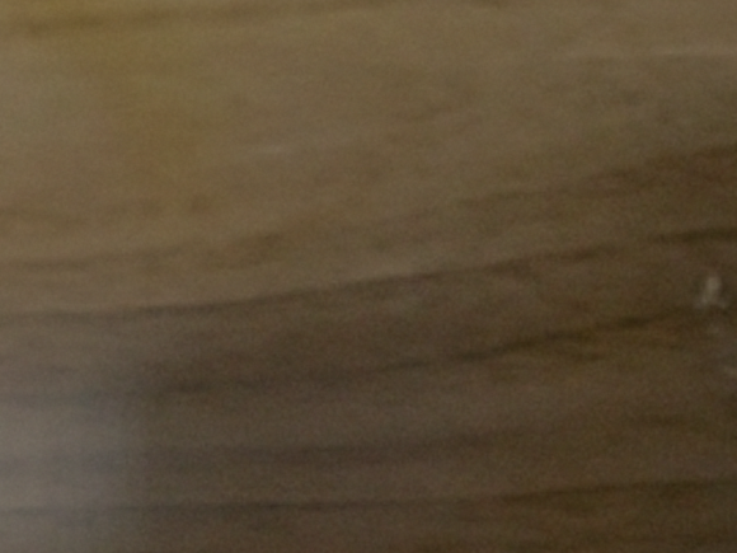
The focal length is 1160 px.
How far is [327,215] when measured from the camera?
13.7 cm

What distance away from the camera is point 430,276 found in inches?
5.42

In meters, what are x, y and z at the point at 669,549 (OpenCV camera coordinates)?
(0.035, 0.032, 0.138)

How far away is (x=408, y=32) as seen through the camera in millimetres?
138

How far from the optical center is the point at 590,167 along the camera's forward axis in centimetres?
13.8

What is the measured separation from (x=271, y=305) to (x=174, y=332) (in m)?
0.012

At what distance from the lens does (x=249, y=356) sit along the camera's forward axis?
0.450ft

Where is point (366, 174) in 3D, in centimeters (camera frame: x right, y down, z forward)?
(0.0, -1.2, 13.7)

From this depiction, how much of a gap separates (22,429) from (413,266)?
51 mm

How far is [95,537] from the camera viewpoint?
0.137 meters

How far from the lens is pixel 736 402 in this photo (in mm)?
138

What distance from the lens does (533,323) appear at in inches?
5.42

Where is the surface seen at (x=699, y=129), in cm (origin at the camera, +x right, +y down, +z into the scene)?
(3.8, -1.7, 13.8)

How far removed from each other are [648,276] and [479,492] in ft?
0.106

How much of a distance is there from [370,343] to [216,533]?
29 millimetres

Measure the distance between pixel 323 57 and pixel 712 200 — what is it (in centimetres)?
4.8

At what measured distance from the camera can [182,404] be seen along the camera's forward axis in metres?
0.137
